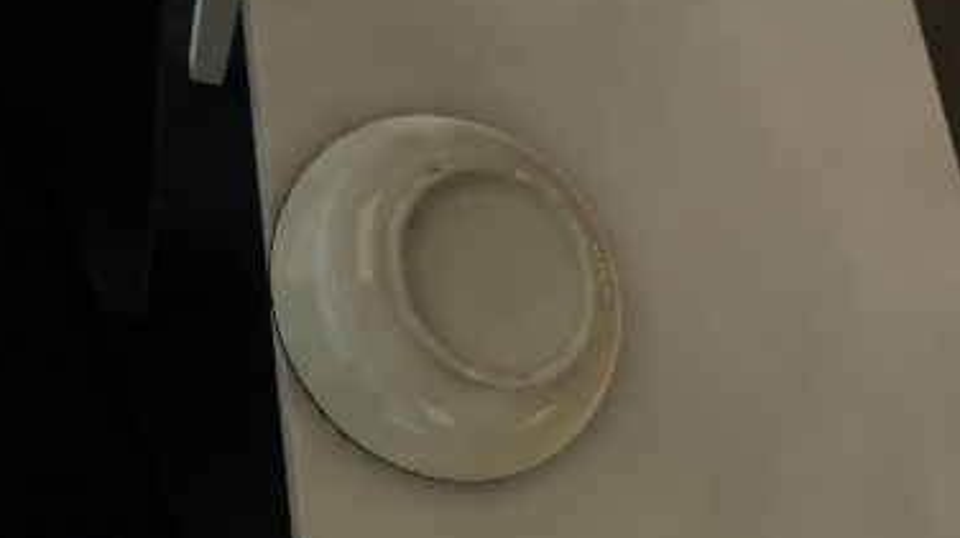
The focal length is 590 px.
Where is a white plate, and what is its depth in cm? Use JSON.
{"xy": [463, 228], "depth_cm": 25.9}
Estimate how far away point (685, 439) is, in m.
0.354
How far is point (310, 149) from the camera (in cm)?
25.9
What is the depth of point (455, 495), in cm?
26.3
